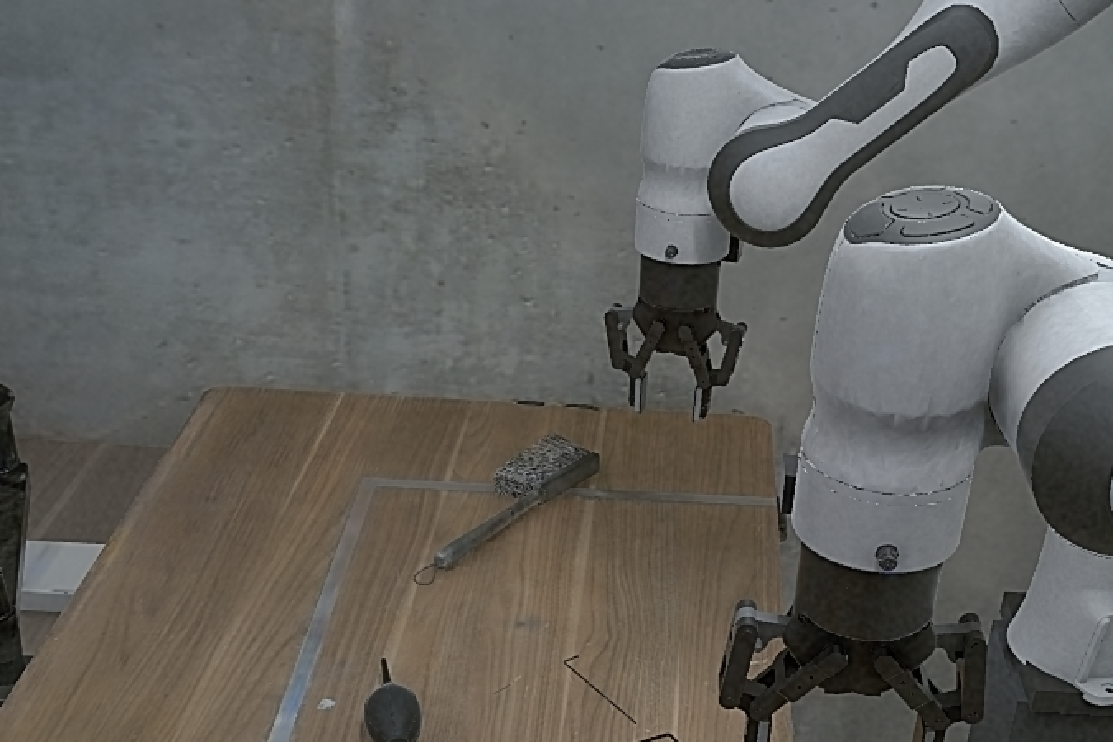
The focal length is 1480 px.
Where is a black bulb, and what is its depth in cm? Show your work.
Position in the image: (393, 729)
Edge pixels: (366, 727), (410, 691)
Size in the image = sqrt((410 - 366)**2 + (727 - 691)**2) = 57 px
Real size ~ 5.1 cm
Distance from the camera = focal length * real size / size in the image = 1480 * 5.1 / 57 = 132.4 cm
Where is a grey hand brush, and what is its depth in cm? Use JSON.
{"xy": [568, 465], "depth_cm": 175.2}
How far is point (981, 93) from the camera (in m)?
1.710
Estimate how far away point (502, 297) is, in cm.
187.7
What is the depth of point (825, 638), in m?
0.807
